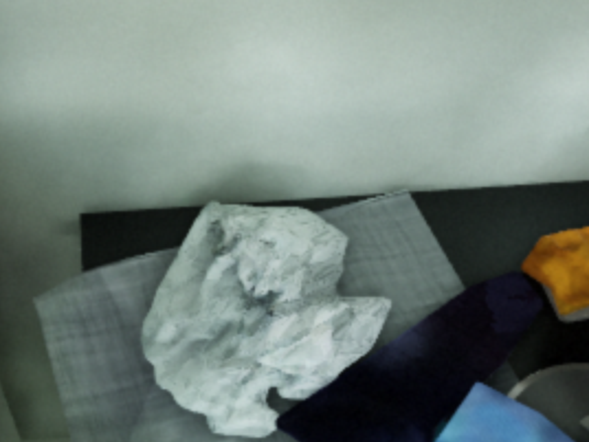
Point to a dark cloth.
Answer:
(425, 381)

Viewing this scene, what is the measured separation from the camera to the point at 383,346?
3.174ft

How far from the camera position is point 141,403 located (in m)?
0.888

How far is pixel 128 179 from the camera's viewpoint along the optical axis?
1.016 metres

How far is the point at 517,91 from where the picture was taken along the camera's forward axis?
3.314ft

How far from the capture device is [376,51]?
92.7 cm

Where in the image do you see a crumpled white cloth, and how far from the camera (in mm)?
(247, 322), 889 mm
